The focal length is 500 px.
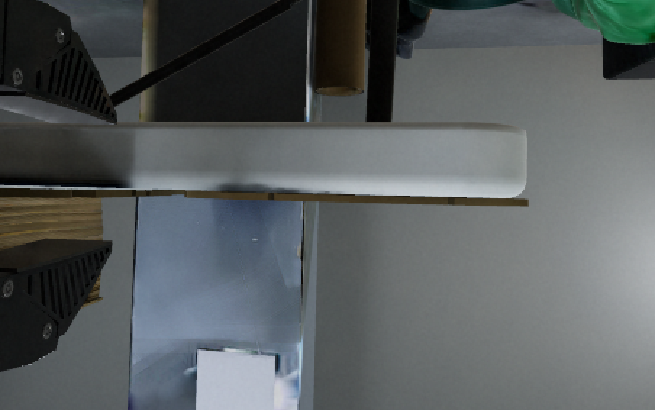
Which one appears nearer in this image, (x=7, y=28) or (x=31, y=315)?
(x=7, y=28)

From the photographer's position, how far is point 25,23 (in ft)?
0.41

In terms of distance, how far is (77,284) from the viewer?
0.545 feet

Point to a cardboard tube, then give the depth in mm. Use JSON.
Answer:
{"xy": [335, 18], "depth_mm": 933}

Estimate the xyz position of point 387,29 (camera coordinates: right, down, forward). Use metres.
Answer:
(0.053, -0.158, 0.449)

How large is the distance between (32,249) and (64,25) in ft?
0.25

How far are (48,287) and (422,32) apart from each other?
1.15 meters

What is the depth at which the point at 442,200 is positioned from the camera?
31.6cm

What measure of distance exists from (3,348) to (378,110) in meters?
0.39

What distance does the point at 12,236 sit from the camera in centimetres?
66.6

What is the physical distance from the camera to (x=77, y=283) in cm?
16.6

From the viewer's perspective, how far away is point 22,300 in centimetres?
13.3

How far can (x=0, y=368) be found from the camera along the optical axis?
4.93 inches

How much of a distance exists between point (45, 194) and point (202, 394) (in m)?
0.80

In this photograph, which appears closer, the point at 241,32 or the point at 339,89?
the point at 241,32

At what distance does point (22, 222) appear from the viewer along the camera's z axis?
0.69 m

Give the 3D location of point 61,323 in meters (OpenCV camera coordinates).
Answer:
(-0.086, 0.038, 0.157)

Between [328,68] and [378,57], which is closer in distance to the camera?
[378,57]
